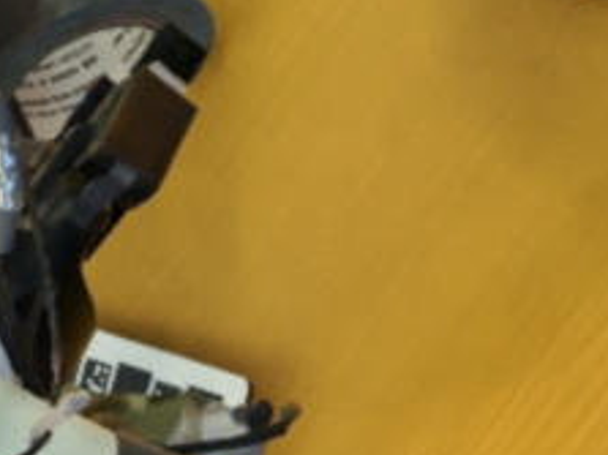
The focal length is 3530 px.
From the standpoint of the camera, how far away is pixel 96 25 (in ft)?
4.91

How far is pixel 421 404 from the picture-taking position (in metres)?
1.49

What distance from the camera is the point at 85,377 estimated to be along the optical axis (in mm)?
1556

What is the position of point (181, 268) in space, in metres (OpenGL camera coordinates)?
(-0.054, -0.018, -1.562)

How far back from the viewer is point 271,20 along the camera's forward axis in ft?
5.12

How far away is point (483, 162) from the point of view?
149.4 centimetres

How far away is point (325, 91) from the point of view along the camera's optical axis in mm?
1540

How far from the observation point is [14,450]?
1137 mm

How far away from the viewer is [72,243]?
1318mm

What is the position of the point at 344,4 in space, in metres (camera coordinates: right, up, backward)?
(0.018, 0.098, -1.543)

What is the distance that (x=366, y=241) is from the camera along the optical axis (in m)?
1.52
